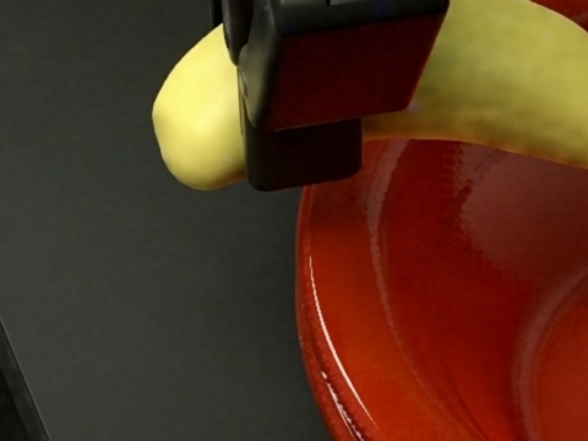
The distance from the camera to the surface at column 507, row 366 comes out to 23.1 inches.
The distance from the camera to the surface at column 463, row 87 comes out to 20.5 inches.
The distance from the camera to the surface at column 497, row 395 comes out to 22.7 inches.
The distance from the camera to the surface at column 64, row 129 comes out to 25.4 inches.
